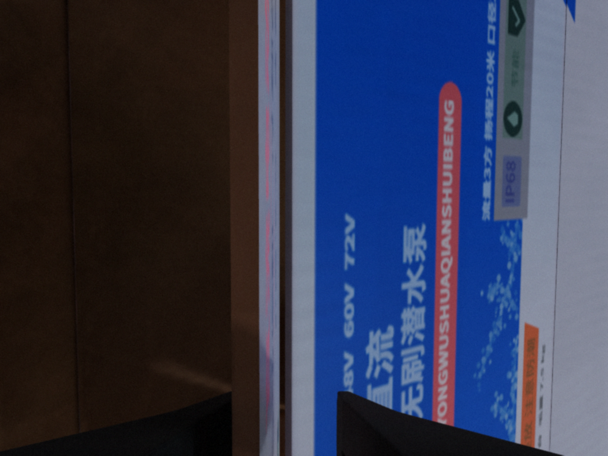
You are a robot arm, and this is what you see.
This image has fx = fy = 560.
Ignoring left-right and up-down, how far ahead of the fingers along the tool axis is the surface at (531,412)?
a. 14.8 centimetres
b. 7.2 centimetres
a
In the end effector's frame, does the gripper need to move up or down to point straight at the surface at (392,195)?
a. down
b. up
b
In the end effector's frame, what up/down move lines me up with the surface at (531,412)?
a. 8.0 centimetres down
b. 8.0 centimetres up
a
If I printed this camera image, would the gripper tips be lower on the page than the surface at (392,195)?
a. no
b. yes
b
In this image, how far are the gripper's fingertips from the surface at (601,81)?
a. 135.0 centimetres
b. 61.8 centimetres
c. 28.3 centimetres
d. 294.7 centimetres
c
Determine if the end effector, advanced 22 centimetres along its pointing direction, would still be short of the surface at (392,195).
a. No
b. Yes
a
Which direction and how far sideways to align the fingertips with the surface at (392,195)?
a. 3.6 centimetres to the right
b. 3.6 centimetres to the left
a
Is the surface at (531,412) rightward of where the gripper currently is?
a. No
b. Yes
b
